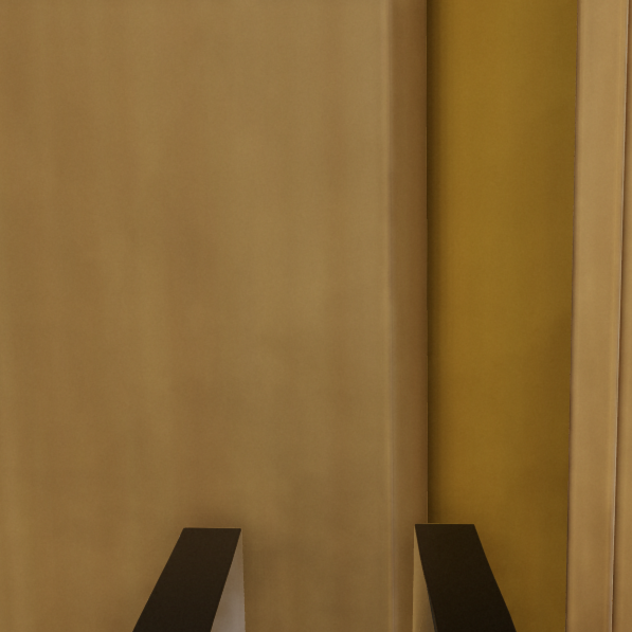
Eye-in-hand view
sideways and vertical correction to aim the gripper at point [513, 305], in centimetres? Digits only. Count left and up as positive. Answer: (-2.5, +3.3)
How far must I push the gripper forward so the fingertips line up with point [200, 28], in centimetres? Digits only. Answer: 2.5
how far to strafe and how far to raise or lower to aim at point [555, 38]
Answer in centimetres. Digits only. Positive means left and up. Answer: (-3.0, +6.9)
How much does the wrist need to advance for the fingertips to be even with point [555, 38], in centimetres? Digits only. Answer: 2.6
